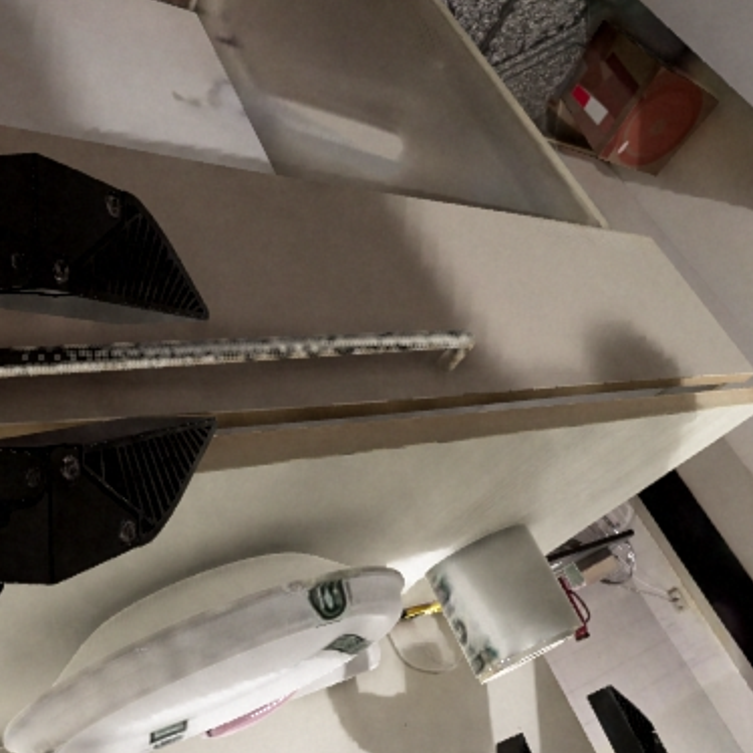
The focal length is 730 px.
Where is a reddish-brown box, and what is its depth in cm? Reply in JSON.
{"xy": [611, 109], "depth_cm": 168.5}
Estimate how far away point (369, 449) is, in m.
0.310
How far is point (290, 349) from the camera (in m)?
0.278
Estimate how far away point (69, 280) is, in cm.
13.6
